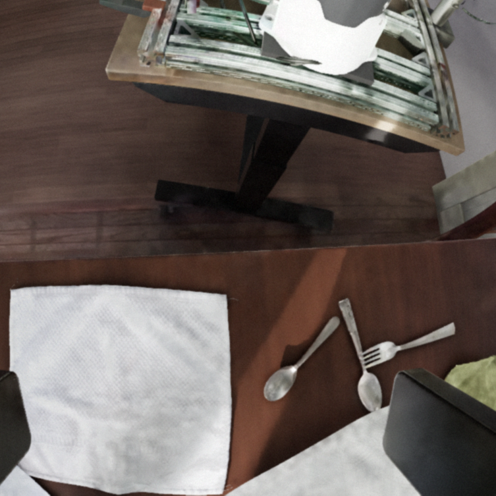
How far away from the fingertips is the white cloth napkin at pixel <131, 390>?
~344 mm

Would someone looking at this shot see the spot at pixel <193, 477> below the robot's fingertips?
yes

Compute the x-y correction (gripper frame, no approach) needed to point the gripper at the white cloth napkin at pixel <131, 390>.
90 mm left / 147 mm down

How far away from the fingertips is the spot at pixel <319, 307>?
~362 mm

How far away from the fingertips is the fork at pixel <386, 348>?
~415 mm

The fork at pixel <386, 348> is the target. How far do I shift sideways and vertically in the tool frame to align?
245 mm right / 111 mm down

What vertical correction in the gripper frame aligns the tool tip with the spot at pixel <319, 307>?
51 mm down

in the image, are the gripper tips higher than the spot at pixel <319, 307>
no

